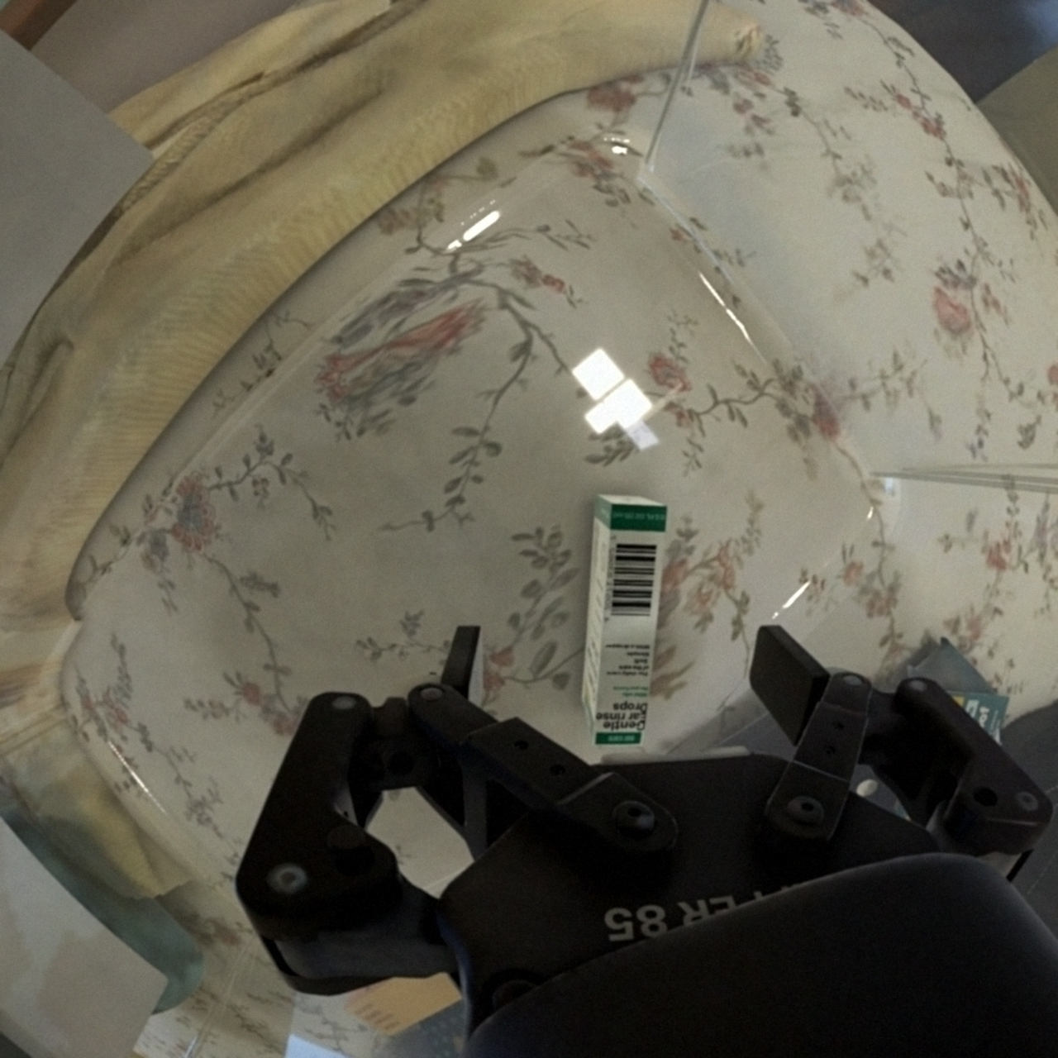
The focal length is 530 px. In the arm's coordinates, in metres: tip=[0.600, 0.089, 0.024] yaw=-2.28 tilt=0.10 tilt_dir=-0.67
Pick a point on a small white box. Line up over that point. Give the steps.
Small white box: pixel (620, 633)
Spot straight below the gripper: (590, 584)
Offset right in the picture ≈ 0.007 m
Offset up in the picture ≈ -0.008 m
Picture right, in the arm's axes = (cos(yaw), sin(yaw)) = (cos(-2.28), sin(-2.28)) = (-0.651, -0.759)
Picture up, in the arm's axes = (-sin(yaw), cos(yaw)) = (0.759, -0.651)
Move = offset right × picture right + offset up × picture up = 0.007 × (-0.651, -0.759) + (-0.008) × (0.759, -0.651) = (-0.011, 0.000) m
Target = tip + move = (0.600, 0.089) + (-0.011, 0.000) = (0.589, 0.089) m
Distance to move = √((-0.011)² + 0.000²) = 0.011 m
Lined up already (within 0.02 m)? 0.011 < 0.02, so yes
